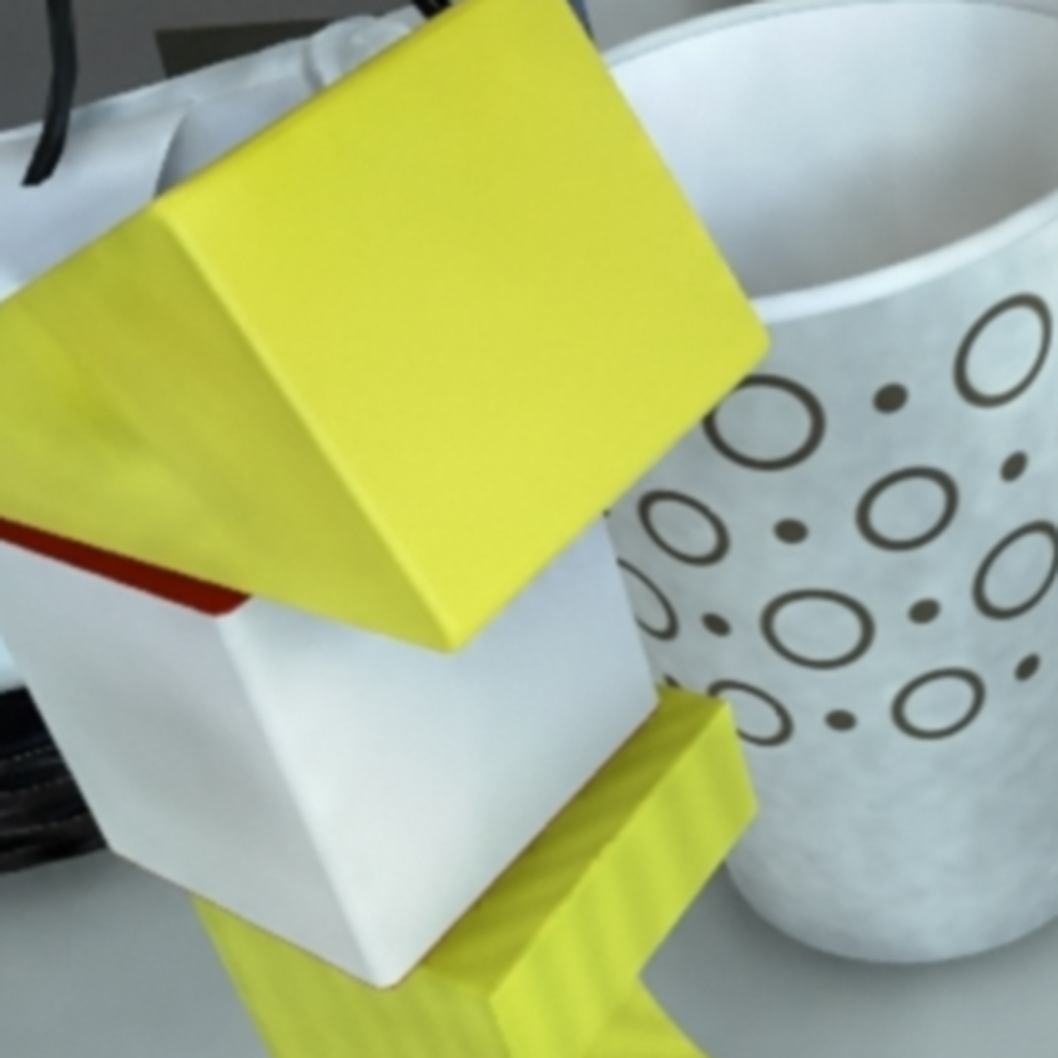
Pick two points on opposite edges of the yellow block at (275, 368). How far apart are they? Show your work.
True span: about 2.6 cm
Edge pixels: (161, 196), (460, 649)
Span in pixels = sqrt((460 - 161)^2 + (649 - 196)^2) = 543 px
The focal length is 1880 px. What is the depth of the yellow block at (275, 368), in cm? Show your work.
Depth = focal length * true span / span in pixels = 1880 * 2.6 / 543 = 9.0 cm
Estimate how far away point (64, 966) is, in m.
0.31
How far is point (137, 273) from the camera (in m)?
0.09
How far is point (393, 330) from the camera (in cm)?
9.3
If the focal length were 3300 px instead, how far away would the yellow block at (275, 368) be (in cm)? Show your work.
Depth = focal length * true span / span in pixels = 3300 * 2.6 / 543 = 15.8 cm
